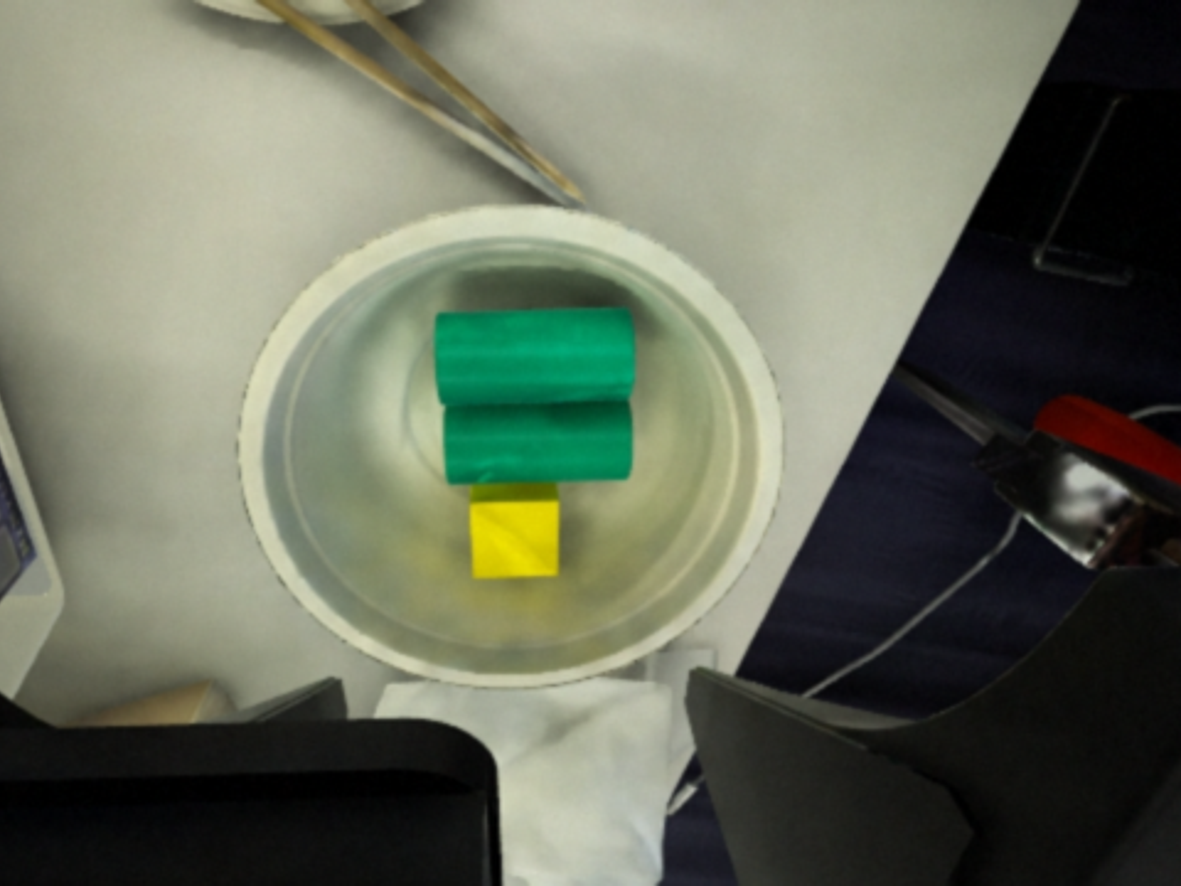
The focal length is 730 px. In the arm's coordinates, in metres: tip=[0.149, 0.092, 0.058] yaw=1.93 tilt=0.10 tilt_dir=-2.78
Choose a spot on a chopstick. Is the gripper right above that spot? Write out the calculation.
Chopstick: pixel (392, 87)
Spot straight below the gripper: (512, 482)
Gap right in the image ≈ -0.030 m
Gap up in the image ≈ 0.116 m
Image right, in the arm's axes = (cos(yaw), sin(yaw)) = (cos(1.93), sin(1.93)) = (-0.352, 0.936)
Image up, in the arm's axes = (-sin(yaw), cos(yaw)) = (-0.936, -0.352)
Move = gap right × image right + gap up × image up = -0.030 × (-0.352, 0.936) + 0.116 × (-0.936, -0.352) = (-0.098, -0.069) m
Target = tip + move = (0.149, 0.092) + (-0.098, -0.069) = (0.051, 0.023) m
Distance to move = √((-0.098)² + (-0.069)²) = 0.120 m
Lined up (within 0.02 m)? 0.120 ≥ 0.02, so no
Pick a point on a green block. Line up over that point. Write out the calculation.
Green block: pixel (525, 449)
Spot straight below the gripper: (512, 482)
Gap right in the image ≈ 0.004 m
Gap up in the image ≈ 0.014 m
Image right, in the arm's axes = (cos(yaw), sin(yaw)) = (cos(1.93), sin(1.93)) = (-0.352, 0.936)
Image up, in the arm's axes = (-sin(yaw), cos(yaw)) = (-0.936, -0.352)
Move = gap right × image right + gap up × image up = 0.004 × (-0.352, 0.936) + 0.014 × (-0.936, -0.352) = (-0.015, -0.001) m
Target = tip + move = (0.149, 0.092) + (-0.015, -0.001) = (0.134, 0.091) m
Distance to move = √((-0.015)² + (-0.001)²) = 0.015 m
Lined up to begin with (within 0.02 m)? 0.015 < 0.02, so yes
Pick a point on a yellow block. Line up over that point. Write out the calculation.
Yellow block: pixel (500, 510)
Spot straight below the gripper: (512, 482)
Gap right in the image ≈ -0.004 m
Gap up in the image ≈ -0.007 m
Image right, in the arm's axes = (cos(yaw), sin(yaw)) = (cos(1.93), sin(1.93)) = (-0.352, 0.936)
Image up, in the arm's axes = (-sin(yaw), cos(yaw)) = (-0.936, -0.352)
Move = gap right × image right + gap up × image up = -0.004 × (-0.352, 0.936) + (-0.007) × (-0.936, -0.352) = (0.008, -0.001) m
Target = tip + move = (0.149, 0.092) + (0.008, -0.001) = (0.157, 0.091) m
Distance to move = √(0.008² + (-0.001)²) = 0.008 m
Lined up to begin with (within 0.02 m)? 0.008 < 0.02, so yes
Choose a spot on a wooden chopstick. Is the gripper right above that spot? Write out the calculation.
Wooden chopstick: pixel (456, 84)
Spot straight below the gripper: (512, 482)
Gap right in the image ≈ -0.013 m
Gap up in the image ≈ 0.117 m
Image right, in the arm's axes = (cos(yaw), sin(yaw)) = (cos(1.93), sin(1.93)) = (-0.352, 0.936)
Image up, in the arm's axes = (-sin(yaw), cos(yaw)) = (-0.936, -0.352)
Move = gap right × image right + gap up × image up = -0.013 × (-0.352, 0.936) + 0.117 × (-0.936, -0.352) = (-0.105, -0.053) m
Target = tip + move = (0.149, 0.092) + (-0.105, -0.053) = (0.044, 0.039) m
Distance to move = √((-0.105)² + (-0.053)²) = 0.118 m
Lined up (within 0.02 m)? 0.118 ≥ 0.02, so no
